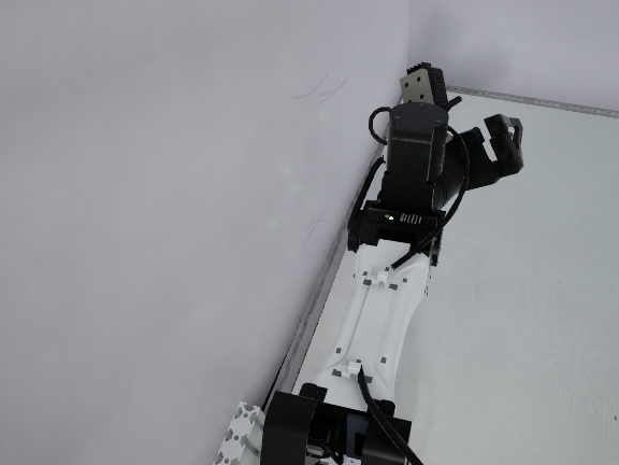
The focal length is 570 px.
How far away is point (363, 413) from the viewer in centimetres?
36.5

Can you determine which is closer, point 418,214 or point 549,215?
point 418,214

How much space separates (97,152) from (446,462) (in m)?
0.602

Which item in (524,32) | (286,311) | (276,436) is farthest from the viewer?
(524,32)

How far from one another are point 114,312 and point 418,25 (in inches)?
32.92

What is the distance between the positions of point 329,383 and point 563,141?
0.829 metres

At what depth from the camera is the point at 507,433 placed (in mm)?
758

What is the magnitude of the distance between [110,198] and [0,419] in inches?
6.23

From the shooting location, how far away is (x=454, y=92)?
3.724ft

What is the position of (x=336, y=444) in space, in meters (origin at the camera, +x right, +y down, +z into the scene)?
(0.019, 0.146, 0.394)

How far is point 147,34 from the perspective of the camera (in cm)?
40.2

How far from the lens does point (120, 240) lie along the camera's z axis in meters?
0.437

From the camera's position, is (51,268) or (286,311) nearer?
(51,268)

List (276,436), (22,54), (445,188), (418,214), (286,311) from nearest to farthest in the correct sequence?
(22,54) < (276,436) < (418,214) < (445,188) < (286,311)

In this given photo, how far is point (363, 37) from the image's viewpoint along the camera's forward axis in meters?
0.840

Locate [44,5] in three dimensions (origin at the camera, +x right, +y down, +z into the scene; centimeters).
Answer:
(-14.5, -12.4, 31.9)

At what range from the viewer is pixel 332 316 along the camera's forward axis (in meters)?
0.890

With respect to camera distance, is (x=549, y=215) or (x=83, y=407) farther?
(x=549, y=215)

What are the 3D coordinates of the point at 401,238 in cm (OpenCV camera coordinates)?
(8.1, 0.5, 50.3)

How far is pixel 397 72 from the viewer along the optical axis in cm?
108.4

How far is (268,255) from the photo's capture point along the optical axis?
2.359 ft

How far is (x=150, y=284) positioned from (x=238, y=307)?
0.641 feet

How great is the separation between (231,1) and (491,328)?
59.7 cm
